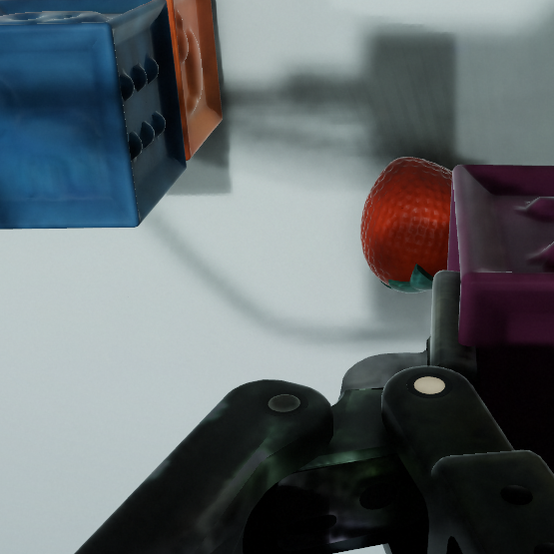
From where the camera is, is the orange block @ <183, 18> the more distant one compared to the spot at <29, 219>? Reply YES or NO.
YES
camera to the blue block @ <93, 75> distance pls
Answer in a sentence.
As far as I can tell, the blue block @ <93, 75> is 255 mm from the camera.
Depth estimate for the spot at <124, 253>, please. Answer in a sentence.
The depth of the spot at <124, 253> is 390 mm.
closer to camera: the spot at <523, 28> or the spot at <60, 105>? Answer in a sentence.
Between the spot at <523, 28> and the spot at <60, 105>, the one that comes first in depth is the spot at <60, 105>.
Estimate the distance that separates the spot at <124, 253> and the spot at <376, 290>. Answer in a sentence.
Between the spot at <124, 253> and the spot at <376, 290>, the distance is 102 mm.
Tell me how much more distant the spot at <376, 290> is than the spot at <108, 538>. Answer in a sentence.
Relative to the camera, the spot at <376, 290> is deeper than the spot at <108, 538> by 282 mm.
Depth to the spot at <87, 295>, please. Answer in a sentence.
In camera coordinates, the spot at <87, 295> has a depth of 400 mm.
how far away is the orange block @ <183, 18> from the blue block @ <93, 75>
Answer in a sentence.
The estimated distance from the orange block @ <183, 18> to the blue block @ <93, 75> is 76 mm.
